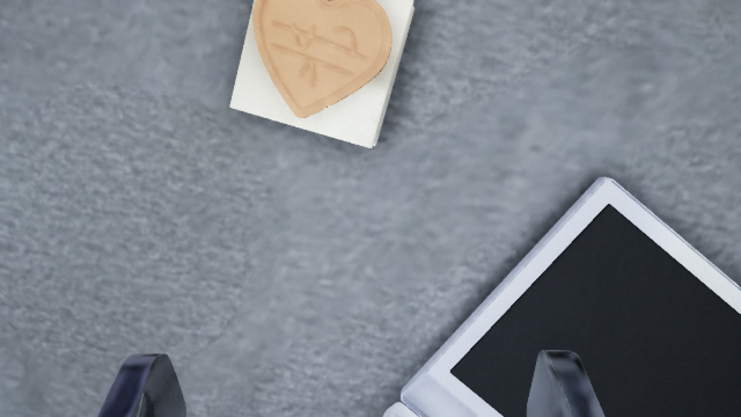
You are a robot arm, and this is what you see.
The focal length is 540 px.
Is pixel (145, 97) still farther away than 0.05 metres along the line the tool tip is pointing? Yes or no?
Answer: yes
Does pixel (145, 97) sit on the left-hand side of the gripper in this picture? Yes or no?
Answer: yes
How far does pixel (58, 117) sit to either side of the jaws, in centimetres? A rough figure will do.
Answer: left 12 centimetres
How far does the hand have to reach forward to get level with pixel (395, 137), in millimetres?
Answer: 104 millimetres
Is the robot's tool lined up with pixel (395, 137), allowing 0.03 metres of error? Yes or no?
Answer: yes
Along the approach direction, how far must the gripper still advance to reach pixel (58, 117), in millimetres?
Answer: 118 millimetres
